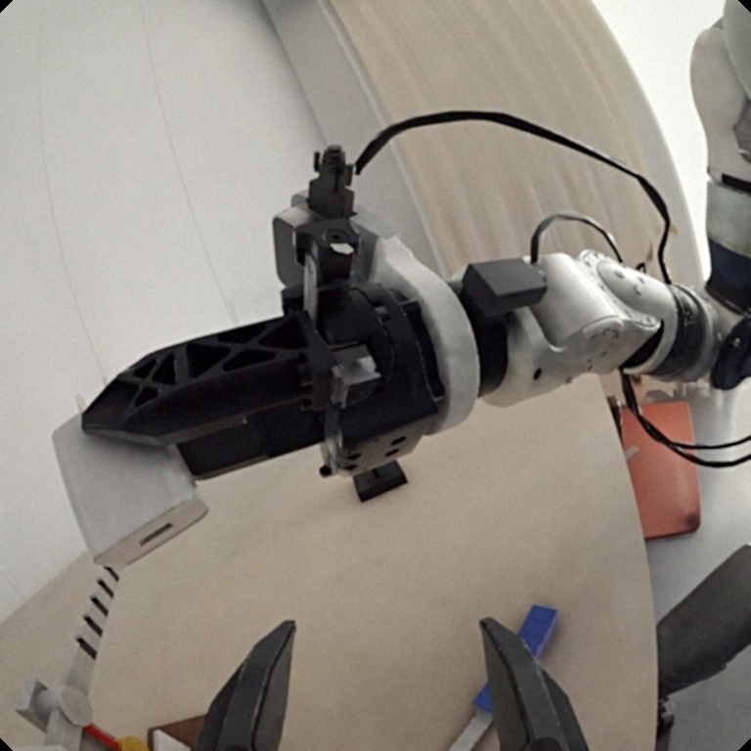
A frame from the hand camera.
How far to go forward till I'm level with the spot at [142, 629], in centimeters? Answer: 10.9 cm
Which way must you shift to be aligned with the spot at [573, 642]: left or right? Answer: right
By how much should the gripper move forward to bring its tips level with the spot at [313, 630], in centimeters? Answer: 9.7 cm
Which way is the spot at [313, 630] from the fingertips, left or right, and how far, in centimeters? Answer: left by 5.1 cm
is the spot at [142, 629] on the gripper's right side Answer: no
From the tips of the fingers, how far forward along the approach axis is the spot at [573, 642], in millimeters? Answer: 28 mm
